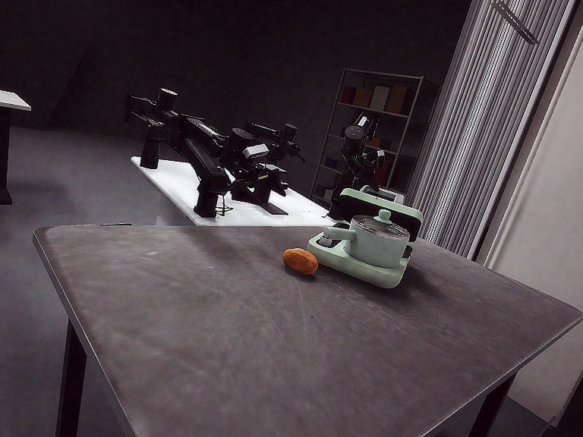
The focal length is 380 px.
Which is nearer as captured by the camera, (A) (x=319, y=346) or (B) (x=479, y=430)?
(A) (x=319, y=346)

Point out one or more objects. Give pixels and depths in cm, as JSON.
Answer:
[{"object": "orange brown food", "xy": [297, 259], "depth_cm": 94.2}, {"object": "clear lid", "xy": [387, 228], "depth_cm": 97.0}, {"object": "small green pot", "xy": [363, 237], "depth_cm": 97.3}]

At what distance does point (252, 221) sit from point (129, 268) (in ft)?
1.786

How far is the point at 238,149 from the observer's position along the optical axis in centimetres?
104.2

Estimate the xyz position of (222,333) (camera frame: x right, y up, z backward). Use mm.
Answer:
(-113, -189, -631)

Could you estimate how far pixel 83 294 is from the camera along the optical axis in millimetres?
637

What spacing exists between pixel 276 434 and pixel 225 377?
0.361ft

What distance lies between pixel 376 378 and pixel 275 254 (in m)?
0.486

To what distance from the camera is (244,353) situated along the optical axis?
59.5cm

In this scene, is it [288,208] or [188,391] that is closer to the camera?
[188,391]

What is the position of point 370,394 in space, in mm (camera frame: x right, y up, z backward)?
(119, -265, -575)

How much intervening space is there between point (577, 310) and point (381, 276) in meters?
0.772

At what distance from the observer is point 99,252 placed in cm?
79.5

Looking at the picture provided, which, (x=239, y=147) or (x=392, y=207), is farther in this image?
(x=392, y=207)

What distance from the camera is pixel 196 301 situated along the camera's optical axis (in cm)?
70.6

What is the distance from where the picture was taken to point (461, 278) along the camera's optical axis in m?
1.253

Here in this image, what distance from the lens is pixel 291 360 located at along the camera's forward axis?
0.607m

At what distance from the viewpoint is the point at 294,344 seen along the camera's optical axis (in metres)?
0.651
